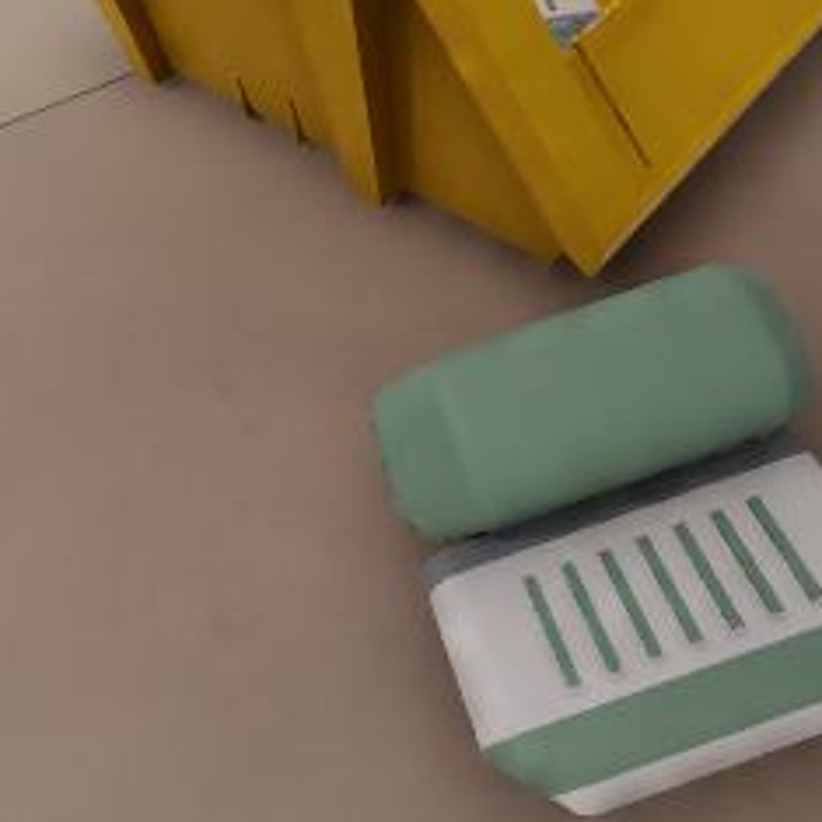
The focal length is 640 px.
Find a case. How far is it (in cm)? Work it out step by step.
Location: (610, 645)
Edges: (568, 311), (731, 765)
Size in pixels = sqrt((731 - 568)^2 + (765 - 311)^2) = 482 px
Real size ≈ 5.0 cm
Depth = focal length * real size / size in pixels = 640 * 5.0 / 482 = 6.6 cm
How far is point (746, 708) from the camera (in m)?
0.066
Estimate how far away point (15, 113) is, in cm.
18.8
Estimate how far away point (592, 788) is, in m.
0.066
